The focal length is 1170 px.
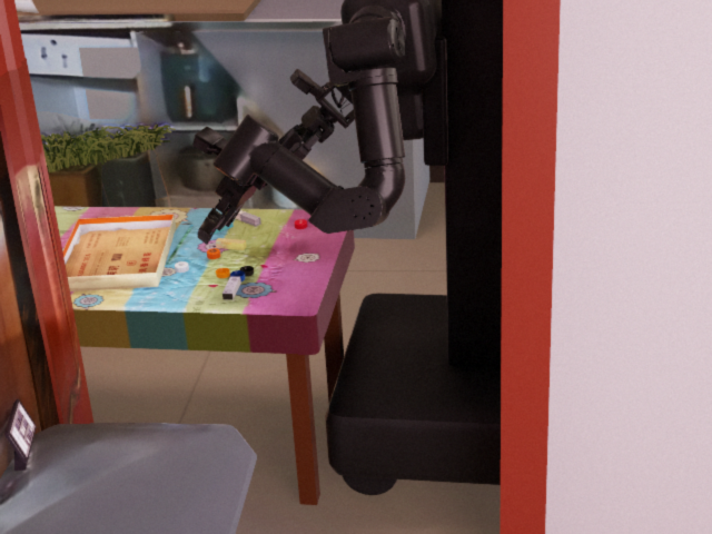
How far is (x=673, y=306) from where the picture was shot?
2071 millimetres

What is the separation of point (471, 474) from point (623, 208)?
0.781 m

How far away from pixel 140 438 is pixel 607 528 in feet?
3.071

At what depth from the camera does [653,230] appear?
2.010 meters

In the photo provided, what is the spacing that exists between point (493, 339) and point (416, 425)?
0.901 ft

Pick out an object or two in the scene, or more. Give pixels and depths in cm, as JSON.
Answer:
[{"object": "small display screen", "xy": [22, 442], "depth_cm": 209.9}, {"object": "cardboard tray", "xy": [92, 266], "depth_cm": 259.9}]

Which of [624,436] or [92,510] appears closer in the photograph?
[92,510]

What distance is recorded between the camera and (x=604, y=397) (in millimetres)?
2179

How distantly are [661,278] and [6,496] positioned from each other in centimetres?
122.2

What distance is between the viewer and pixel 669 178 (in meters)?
1.962

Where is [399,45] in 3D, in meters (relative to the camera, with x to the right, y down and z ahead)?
(0.081, -0.407, 2.139)

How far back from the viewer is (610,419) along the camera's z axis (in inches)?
86.60

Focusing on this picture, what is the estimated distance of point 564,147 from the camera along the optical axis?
1965 mm

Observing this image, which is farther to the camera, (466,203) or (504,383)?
(466,203)

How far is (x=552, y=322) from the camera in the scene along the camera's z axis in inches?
83.54

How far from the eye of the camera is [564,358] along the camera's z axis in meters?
2.153

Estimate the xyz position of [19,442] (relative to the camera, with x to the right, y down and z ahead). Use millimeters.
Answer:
(-602, 313, 2083)

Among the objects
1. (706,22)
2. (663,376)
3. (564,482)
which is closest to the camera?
(706,22)
